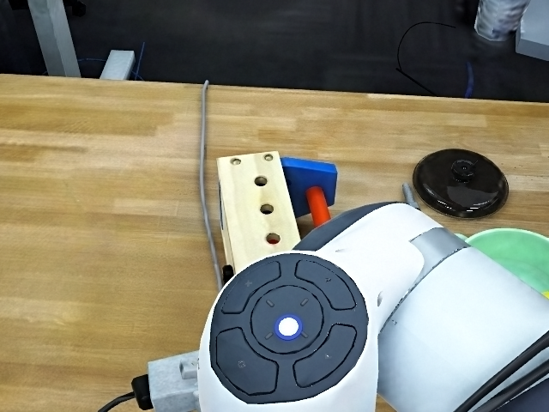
Q: How far apart are the black pot lid seen at <481, 179> and the cord seen at <202, 128> in real space, point to point?
A. 0.088 m B. 0.796 m C. 0.382 m D. 0.183 m
A: C
Q: How far apart are the spot at <506, 352> and the spot at <265, 202> in real space, point to point?
A. 0.447 m B. 0.304 m C. 0.656 m
A: A
Q: How far apart are the spot at <529, 258> and the spot at <215, 152> in real space, point to point?
A. 0.206 m B. 0.099 m C. 0.427 m
A: C
Q: How far apart are the spot at <229, 337> and the spot at <285, 262> in real space, point to point?
A. 0.043 m B. 0.010 m C. 0.020 m
A: A
Q: what depth is the cord seen at <202, 128> at
A. 2.875 m B. 0.992 m C. 1.415 m D. 2.017 m
A: B
Q: Give me the difference in range between the spot at <529, 258> and the spot at <285, 262>, the first being farther.
A. 0.510 m B. 1.507 m C. 0.297 m D. 0.876 m
A: A
Q: Which is further into the scene, the spot at <215, 152> or the spot at <229, 337>?
A. the spot at <215, 152> B. the spot at <229, 337>
A: A
Q: Is distance camera to the black pot lid seen at <481, 179> smaller than 0.7 m?
A. No B. Yes
A: A
